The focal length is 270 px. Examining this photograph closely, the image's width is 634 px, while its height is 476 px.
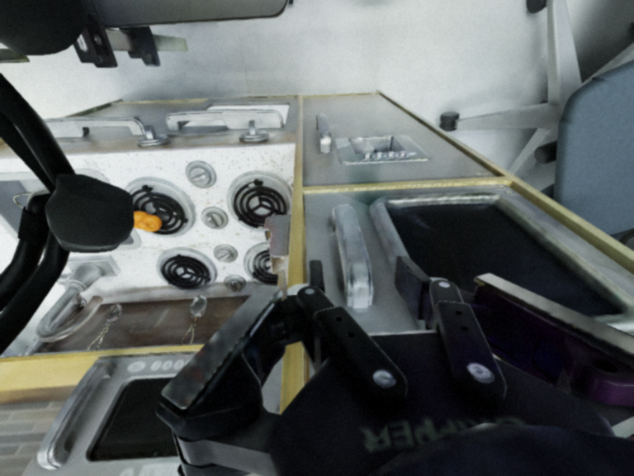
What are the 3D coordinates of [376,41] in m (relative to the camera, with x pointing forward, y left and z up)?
(0.846, -0.191, 0.625)

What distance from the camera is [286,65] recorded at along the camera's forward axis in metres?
0.874

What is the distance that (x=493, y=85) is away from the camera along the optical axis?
93.6 centimetres

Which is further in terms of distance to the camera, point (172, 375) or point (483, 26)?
point (483, 26)

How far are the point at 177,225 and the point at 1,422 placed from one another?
0.435m

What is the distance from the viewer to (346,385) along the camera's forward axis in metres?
0.074

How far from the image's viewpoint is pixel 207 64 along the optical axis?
86.1cm

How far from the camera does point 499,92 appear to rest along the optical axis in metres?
0.949

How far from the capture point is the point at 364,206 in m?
0.292

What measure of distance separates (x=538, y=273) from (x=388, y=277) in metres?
0.113

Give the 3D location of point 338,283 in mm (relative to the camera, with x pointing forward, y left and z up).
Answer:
(201, -16, -34)

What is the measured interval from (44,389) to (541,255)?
73.6 cm

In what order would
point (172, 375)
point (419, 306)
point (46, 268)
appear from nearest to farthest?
point (46, 268) < point (419, 306) < point (172, 375)

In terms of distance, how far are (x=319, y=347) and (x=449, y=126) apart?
3.520ft

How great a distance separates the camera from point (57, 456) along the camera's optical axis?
29.5 centimetres

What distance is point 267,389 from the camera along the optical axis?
359 millimetres

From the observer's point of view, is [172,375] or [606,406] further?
[172,375]
